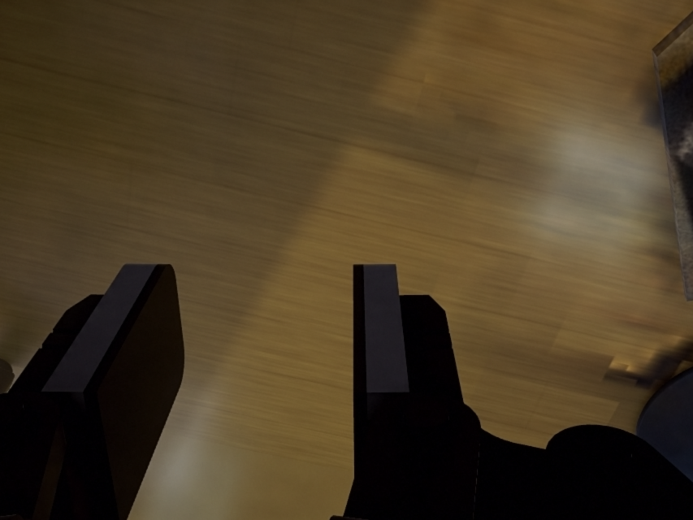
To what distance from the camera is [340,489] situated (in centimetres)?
164.7

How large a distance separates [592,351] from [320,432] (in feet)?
1.723

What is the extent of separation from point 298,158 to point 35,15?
1.358 feet

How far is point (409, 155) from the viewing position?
1.228 meters

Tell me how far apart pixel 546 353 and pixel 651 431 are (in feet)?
0.824

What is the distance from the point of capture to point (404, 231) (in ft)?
4.272

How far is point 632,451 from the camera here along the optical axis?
0.279ft

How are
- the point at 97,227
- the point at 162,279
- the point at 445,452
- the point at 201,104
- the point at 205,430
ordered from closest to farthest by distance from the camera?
the point at 445,452
the point at 162,279
the point at 201,104
the point at 97,227
the point at 205,430

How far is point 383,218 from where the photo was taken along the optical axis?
1.292 m

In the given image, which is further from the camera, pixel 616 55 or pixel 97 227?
pixel 97 227

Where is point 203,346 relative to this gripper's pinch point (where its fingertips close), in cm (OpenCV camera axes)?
(-23.9, 14.1, 134.0)

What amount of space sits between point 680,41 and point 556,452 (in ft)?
3.640

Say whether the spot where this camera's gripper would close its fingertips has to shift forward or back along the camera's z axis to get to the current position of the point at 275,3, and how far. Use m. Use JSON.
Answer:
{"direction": "forward", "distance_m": 0.991}

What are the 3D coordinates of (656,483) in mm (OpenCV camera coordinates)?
(31, 22, 81)

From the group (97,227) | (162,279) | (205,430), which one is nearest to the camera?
(162,279)

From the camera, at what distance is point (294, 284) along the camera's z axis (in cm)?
137.8

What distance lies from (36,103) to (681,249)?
99.5 cm

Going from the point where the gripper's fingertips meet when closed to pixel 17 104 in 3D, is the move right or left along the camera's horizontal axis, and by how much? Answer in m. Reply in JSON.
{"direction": "left", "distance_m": 0.473}

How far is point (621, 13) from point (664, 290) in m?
0.468

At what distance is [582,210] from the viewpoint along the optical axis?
125.3 cm

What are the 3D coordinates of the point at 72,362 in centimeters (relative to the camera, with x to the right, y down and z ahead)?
(-3.4, 1.3, 10.4)

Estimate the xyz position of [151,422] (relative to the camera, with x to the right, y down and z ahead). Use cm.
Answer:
(-2.8, 2.3, 12.1)

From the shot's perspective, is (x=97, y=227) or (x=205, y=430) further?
(x=205, y=430)

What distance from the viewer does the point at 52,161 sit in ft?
4.224

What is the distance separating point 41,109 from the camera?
1240 mm

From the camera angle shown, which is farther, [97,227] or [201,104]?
[97,227]

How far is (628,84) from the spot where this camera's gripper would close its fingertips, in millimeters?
1116
